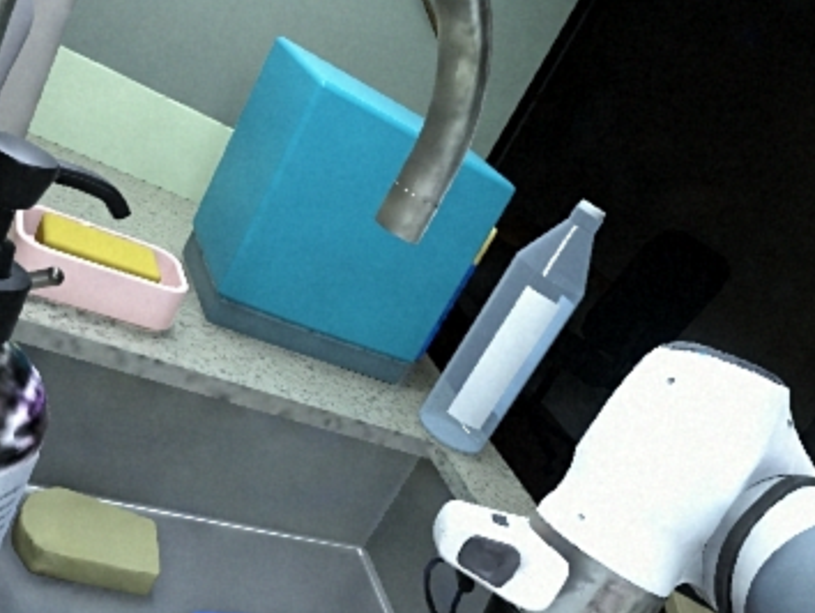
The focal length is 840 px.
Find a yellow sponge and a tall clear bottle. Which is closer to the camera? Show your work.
Yellow sponge: at (123, 561), depth ≈ 64.1 cm
Tall clear bottle: at (519, 335), depth ≈ 76.8 cm
Depths: 64.1 < 76.8
Closer to the camera: yellow sponge
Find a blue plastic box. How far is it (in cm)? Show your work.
Position in the image: (332, 141)
Edges: (264, 342), (400, 106)
Size in pixels = √((400 − 264)² + (342 − 106)²) = 272 px
Actual size ≈ 25.0 cm
Distance = focal length × actual size / size in pixels = 840 × 25.0 / 272 = 77.2 cm
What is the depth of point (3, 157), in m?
0.237
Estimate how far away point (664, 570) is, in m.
0.444
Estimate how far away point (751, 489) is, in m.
0.463
